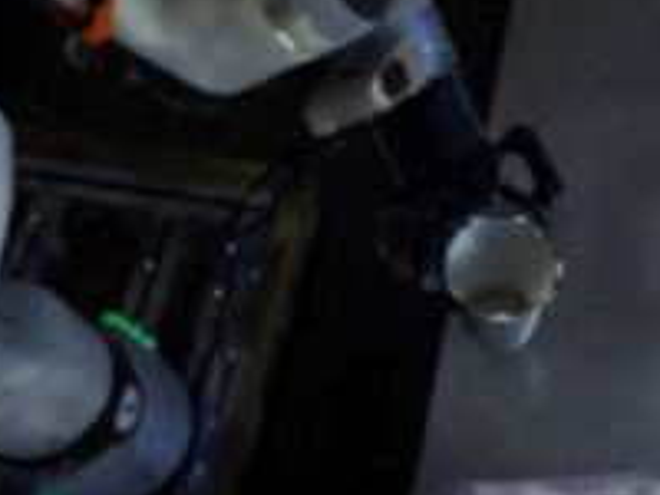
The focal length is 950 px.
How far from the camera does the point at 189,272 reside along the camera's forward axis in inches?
37.98

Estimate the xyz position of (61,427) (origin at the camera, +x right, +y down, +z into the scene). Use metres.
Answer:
(-0.182, 0.123, 0.687)

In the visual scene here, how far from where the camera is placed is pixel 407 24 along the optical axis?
2.131 ft

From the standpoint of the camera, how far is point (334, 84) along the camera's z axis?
0.652m

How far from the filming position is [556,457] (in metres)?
0.787

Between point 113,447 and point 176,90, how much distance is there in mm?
296

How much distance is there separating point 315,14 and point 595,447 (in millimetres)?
441

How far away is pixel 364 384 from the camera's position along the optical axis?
5.303 feet

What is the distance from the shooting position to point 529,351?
2.720 feet

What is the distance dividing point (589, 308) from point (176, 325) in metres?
0.393

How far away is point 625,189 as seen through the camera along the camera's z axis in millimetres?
877

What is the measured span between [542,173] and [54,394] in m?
0.377

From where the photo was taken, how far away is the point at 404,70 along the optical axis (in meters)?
0.639

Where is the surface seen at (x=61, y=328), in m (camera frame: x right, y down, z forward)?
(-0.175, 0.053, 0.657)
